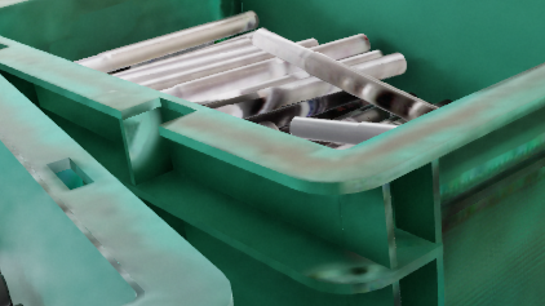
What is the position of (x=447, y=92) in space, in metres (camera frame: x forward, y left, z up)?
(0.453, -0.083, 0.029)

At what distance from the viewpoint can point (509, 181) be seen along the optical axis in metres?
0.29

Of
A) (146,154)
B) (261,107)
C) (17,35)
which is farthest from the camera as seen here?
(17,35)

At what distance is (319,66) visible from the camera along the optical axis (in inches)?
17.04

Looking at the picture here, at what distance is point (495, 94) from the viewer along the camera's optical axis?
273 millimetres

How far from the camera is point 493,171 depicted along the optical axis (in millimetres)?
289

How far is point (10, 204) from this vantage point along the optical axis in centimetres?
28.9

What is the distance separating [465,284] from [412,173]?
0.06 m

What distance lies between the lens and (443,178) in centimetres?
27.5

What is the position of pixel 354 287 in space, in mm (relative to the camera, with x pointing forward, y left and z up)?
(243, -21, -34)

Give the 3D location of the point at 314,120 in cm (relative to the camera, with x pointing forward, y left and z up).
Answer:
(41.5, -1.8, 1.4)

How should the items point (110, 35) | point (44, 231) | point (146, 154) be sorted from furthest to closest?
point (110, 35)
point (146, 154)
point (44, 231)

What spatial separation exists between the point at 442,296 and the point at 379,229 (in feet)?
0.11

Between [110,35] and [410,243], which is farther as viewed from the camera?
[110,35]

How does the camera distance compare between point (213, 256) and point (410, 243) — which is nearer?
point (410, 243)

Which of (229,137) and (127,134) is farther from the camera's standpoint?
(127,134)

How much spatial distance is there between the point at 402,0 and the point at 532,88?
0.19m

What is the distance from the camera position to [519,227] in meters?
0.31

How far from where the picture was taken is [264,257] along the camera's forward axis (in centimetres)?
26.2

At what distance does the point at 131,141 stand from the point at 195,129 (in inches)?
1.60

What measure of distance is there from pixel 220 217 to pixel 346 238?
0.149 feet

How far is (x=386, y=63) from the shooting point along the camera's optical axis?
17.88 inches

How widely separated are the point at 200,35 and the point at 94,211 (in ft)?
0.98
